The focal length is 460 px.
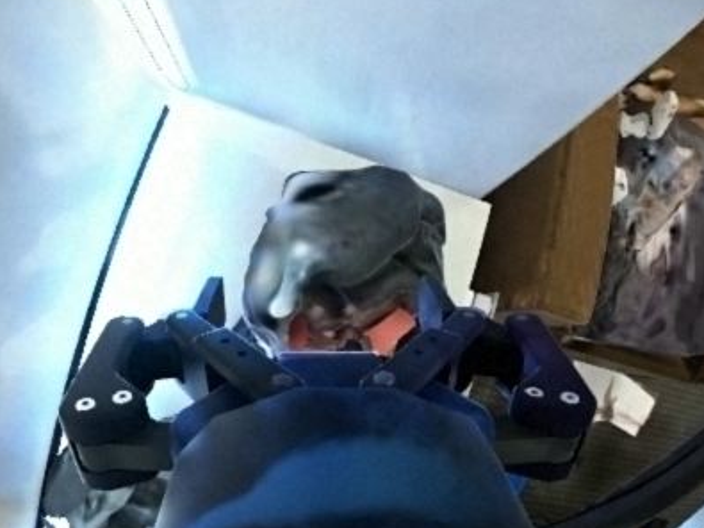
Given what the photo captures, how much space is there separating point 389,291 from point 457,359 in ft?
0.485

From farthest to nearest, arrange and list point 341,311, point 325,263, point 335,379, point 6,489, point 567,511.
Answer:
point 567,511 → point 6,489 → point 341,311 → point 325,263 → point 335,379

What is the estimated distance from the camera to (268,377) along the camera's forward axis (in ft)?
0.373

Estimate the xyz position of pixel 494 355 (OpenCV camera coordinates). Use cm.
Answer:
(5.0, 3.3, 15.6)

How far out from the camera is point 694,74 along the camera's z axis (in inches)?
28.43

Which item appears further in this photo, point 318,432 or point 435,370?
point 435,370

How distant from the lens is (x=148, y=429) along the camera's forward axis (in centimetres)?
10.7

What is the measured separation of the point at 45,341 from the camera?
14.71 inches

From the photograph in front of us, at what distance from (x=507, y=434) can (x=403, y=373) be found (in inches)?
1.29

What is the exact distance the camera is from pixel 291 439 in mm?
67

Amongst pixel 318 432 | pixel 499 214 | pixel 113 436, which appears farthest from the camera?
pixel 499 214

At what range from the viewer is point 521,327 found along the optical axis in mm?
148

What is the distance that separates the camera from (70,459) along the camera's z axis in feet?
1.398

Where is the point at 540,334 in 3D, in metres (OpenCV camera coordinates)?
(0.063, 0.024, 0.143)

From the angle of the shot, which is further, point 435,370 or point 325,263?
point 325,263

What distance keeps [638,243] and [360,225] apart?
0.729 m

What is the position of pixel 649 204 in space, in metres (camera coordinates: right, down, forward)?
(0.581, -0.097, 0.762)

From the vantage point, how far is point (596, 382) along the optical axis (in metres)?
1.357

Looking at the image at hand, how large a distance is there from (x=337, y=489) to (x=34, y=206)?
344mm

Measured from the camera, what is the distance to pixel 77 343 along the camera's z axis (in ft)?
1.467

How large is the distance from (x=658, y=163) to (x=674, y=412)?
1.133 m

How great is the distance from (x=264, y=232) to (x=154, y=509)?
1.315 feet

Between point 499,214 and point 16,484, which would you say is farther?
point 499,214
